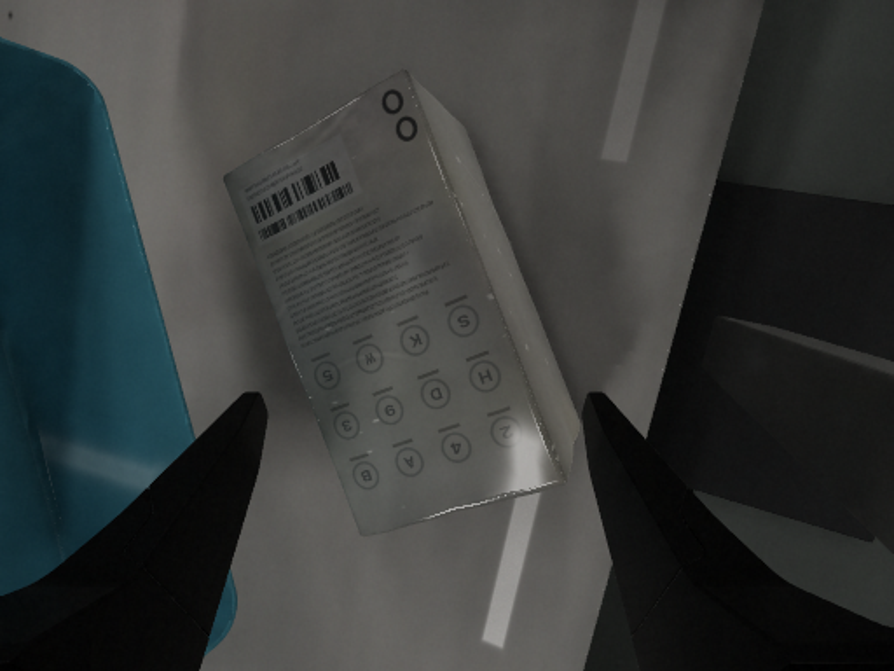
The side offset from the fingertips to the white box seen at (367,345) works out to 26 mm left.
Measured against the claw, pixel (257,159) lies left.
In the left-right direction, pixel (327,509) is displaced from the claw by 69 mm left.
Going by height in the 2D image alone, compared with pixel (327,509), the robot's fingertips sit higher.
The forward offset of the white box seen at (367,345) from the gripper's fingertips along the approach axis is 60 mm.
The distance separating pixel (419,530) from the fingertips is 190 mm.
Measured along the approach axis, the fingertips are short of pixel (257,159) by 117 mm.
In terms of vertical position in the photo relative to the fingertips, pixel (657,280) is further up.
